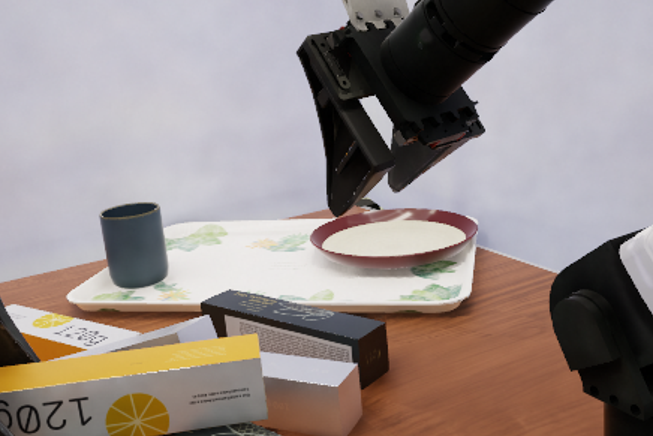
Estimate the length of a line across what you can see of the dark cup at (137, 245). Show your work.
Real span ≈ 6.8 cm
Edges: (105, 251), (164, 241)
Span in pixels = √((164 - 105)² + (251 - 241)²) = 60 px
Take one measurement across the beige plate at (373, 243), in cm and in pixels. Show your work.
Real span ≈ 19.8 cm
Edges: (310, 238), (471, 238)
Span in pixels = 471 - 310 = 161 px
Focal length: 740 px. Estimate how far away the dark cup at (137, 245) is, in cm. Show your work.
Depth = focal length × real span / span in pixels = 740 × 6.8 / 60 = 83.9 cm
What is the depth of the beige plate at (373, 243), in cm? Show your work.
Depth = focal length × real span / span in pixels = 740 × 19.8 / 161 = 91.0 cm
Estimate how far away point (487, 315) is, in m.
0.708
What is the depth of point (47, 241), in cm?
100.5
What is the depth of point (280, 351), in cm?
63.6
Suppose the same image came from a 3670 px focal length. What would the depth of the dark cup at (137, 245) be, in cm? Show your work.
Depth = focal length × real span / span in pixels = 3670 × 6.8 / 60 = 415.9 cm
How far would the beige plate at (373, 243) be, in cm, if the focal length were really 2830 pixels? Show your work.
Depth = focal length × real span / span in pixels = 2830 × 19.8 / 161 = 348.0 cm
